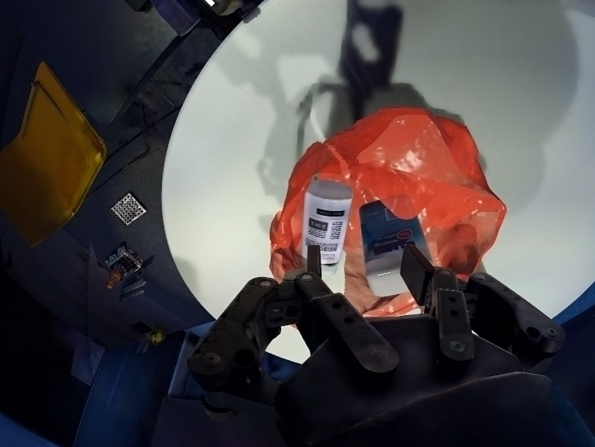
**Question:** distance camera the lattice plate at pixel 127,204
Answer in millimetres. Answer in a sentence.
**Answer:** Seen from the camera, the lattice plate at pixel 127,204 lies at a depth of 1683 millimetres.

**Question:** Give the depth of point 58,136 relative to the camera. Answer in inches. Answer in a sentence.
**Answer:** The z-distance from the camera to point 58,136 is 24.5 inches.

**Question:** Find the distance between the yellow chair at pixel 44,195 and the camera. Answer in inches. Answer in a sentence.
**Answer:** The yellow chair at pixel 44,195 sits 27.4 inches from the camera.

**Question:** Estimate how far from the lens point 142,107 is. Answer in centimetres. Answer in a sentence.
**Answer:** Relative to the camera, point 142,107 sits at a depth of 124.7 centimetres.

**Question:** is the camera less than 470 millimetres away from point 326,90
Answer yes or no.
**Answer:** Yes.

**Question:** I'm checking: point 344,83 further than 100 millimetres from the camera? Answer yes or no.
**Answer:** Yes.

